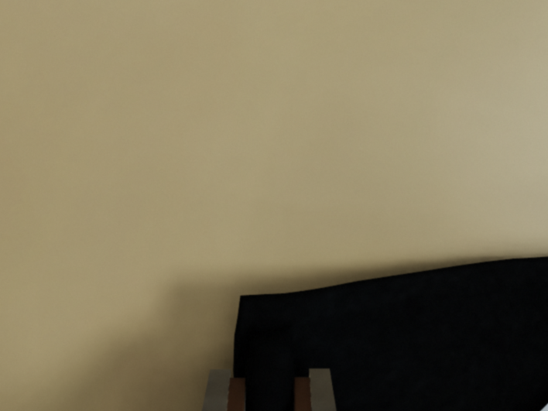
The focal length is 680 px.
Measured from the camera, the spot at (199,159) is 16.7 cm away.
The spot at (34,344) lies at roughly 16.7 cm from the camera.
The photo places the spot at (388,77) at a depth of 16.7 cm.
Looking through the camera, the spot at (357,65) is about 16.7 cm away.
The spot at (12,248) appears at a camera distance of 16.8 cm.
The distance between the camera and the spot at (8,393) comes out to 16.7 cm.
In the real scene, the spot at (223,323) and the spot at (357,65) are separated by 7.1 cm, point to point.
